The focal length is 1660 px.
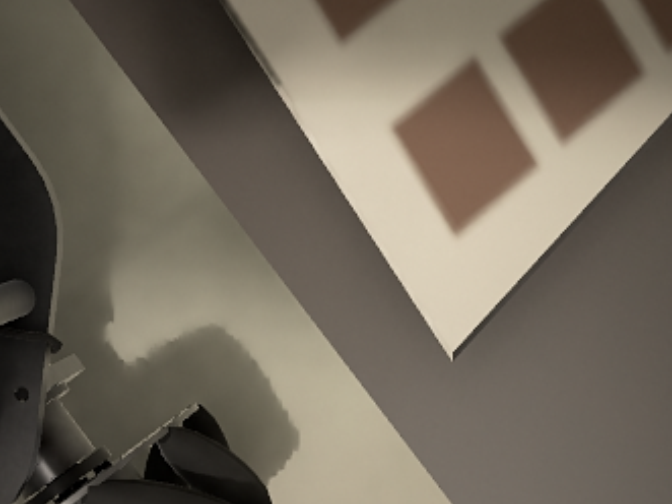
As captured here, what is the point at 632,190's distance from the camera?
0.207m

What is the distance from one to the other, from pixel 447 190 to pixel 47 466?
2.477ft

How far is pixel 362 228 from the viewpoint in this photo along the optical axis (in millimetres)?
213

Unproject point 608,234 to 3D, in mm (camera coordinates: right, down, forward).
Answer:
(34, -2, 208)

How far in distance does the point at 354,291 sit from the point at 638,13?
4.9cm

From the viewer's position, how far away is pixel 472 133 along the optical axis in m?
0.206

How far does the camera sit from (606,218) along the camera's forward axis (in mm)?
208

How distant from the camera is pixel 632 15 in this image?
7.94 inches

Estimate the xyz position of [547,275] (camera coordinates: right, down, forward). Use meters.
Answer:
(0.027, 0.003, 0.210)

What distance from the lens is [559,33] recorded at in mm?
203

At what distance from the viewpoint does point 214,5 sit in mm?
213

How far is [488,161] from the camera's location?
8.11 inches

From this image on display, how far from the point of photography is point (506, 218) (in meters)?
0.206

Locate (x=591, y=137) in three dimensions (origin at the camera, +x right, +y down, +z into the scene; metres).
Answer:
(0.031, -0.014, 0.204)
